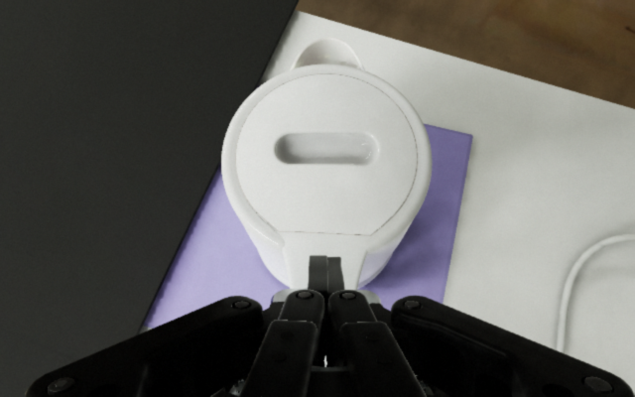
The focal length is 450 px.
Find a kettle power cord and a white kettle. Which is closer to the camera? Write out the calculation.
Kettle power cord: pixel (586, 255), depth ≈ 40.1 cm
White kettle: pixel (287, 171), depth ≈ 25.0 cm
Depths: 25.0 < 40.1
Closer: white kettle
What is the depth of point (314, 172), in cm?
24.8
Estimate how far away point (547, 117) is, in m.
0.456
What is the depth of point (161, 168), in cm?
43.4
